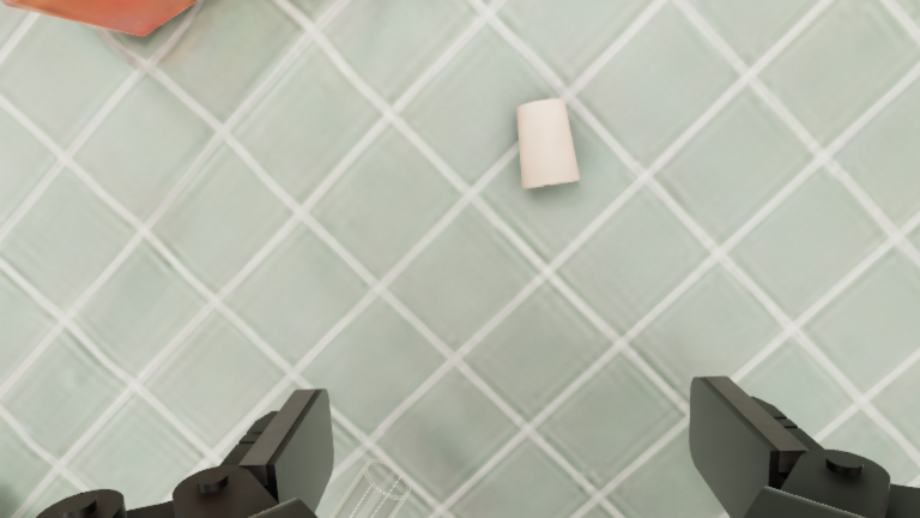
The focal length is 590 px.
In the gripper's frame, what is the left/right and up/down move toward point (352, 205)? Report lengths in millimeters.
It's 52 mm left and 44 mm up in the gripper's frame.

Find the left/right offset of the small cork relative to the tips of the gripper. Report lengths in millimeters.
18 mm right, approximately.

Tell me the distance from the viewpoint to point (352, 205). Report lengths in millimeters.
I'd say 211 mm.

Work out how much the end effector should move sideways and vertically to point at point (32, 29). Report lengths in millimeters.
Move 164 mm left and 105 mm up.

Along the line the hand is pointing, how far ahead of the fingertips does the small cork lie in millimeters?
55 mm.

